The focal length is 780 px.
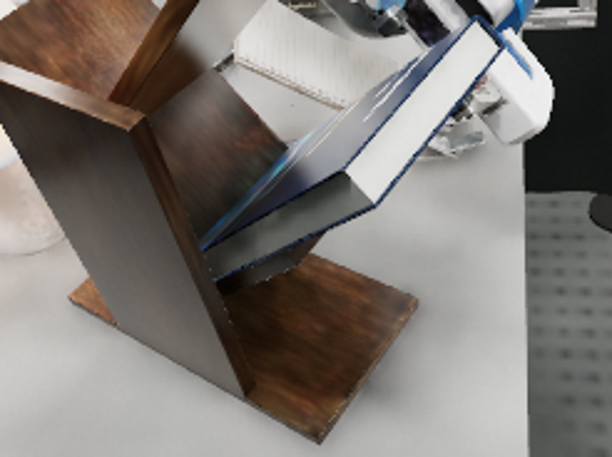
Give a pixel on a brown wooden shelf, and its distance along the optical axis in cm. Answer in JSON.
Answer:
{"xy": [135, 88], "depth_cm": 46.1}

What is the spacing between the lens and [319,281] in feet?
2.35

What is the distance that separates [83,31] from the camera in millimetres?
599

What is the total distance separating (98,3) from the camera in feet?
2.00

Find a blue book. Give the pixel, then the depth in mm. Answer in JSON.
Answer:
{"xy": [299, 212], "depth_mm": 444}

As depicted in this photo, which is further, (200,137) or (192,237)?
(200,137)

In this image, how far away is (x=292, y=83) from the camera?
2.363 ft

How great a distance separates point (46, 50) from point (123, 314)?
235 mm

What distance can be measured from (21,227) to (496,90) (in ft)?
1.67

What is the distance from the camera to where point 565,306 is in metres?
1.71

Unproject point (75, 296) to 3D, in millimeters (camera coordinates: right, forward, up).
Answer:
(-220, 754, -64)

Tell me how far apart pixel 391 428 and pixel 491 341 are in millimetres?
114

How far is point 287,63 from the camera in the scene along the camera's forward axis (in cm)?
73.9

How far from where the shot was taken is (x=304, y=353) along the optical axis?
26.19 inches

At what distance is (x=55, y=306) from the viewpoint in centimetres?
76.5

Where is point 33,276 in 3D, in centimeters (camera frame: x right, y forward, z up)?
(-27.6, 79.9, -4.8)

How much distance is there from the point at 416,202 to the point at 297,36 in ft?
0.68
